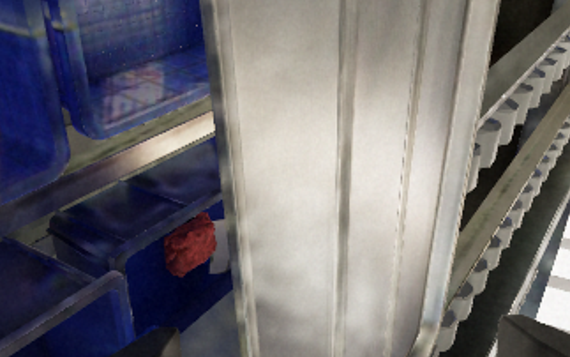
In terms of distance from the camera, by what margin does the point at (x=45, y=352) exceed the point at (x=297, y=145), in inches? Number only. 27.4
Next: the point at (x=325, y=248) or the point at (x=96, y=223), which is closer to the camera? point at (x=325, y=248)
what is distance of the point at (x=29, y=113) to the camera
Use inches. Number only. 24.1
